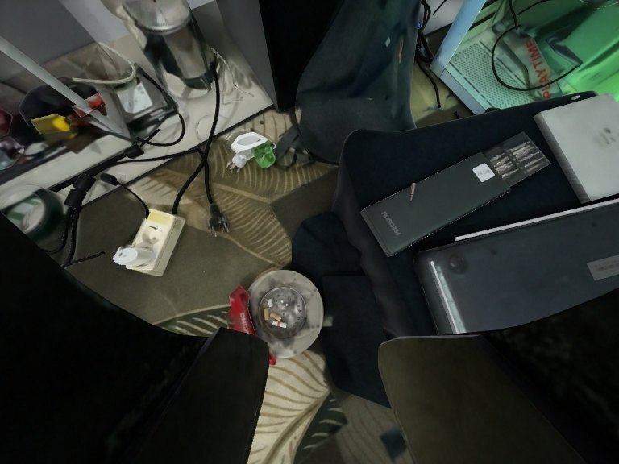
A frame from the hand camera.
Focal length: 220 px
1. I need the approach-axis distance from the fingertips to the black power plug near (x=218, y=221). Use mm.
Around 334 mm.
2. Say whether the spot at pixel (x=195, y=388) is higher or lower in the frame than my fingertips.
Lower.
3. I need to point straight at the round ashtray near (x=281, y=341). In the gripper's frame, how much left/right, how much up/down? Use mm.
Left: 51 mm / down: 200 mm.
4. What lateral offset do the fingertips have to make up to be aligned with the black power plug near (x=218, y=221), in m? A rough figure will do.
Left: 0.18 m.
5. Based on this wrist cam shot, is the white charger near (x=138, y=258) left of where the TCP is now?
Yep.
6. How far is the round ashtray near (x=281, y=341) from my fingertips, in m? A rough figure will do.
Around 0.31 m.
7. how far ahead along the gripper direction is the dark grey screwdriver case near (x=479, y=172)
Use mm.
Around 181 mm.
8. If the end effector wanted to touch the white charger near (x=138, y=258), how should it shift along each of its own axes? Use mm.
Left: 292 mm / down: 66 mm / forward: 268 mm.
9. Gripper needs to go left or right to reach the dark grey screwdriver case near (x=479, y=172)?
Right.
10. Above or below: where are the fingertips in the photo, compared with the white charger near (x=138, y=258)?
Below.
